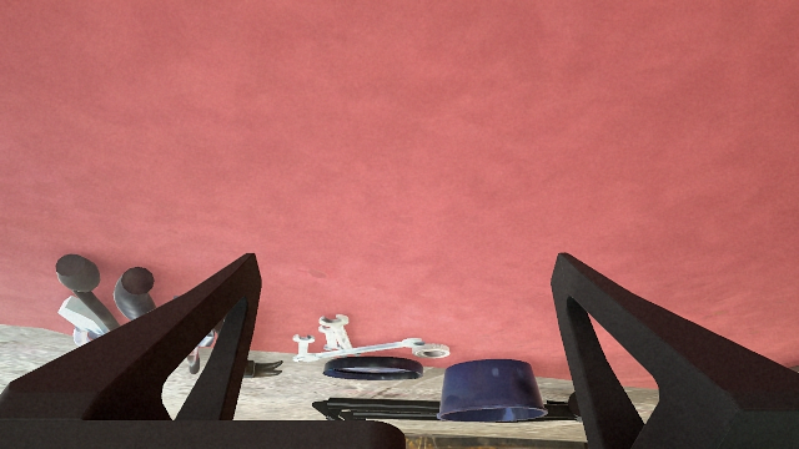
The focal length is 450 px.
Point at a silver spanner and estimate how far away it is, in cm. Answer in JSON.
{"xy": [307, 358], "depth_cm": 53.7}
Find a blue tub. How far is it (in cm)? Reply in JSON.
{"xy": [503, 384], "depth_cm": 55.6}
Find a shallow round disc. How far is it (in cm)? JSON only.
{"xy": [393, 363], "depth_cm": 53.9}
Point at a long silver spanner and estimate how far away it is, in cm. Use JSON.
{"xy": [335, 326], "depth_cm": 44.3}
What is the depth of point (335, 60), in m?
0.177
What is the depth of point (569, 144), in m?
0.219
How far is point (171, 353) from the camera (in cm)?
9.8
